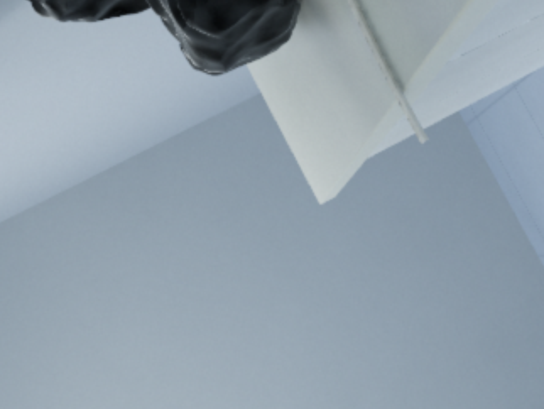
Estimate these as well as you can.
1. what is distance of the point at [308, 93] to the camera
1.66 metres
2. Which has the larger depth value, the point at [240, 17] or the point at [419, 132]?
The point at [240, 17]
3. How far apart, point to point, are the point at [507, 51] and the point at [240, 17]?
0.58 metres
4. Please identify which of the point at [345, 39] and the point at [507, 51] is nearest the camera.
The point at [345, 39]
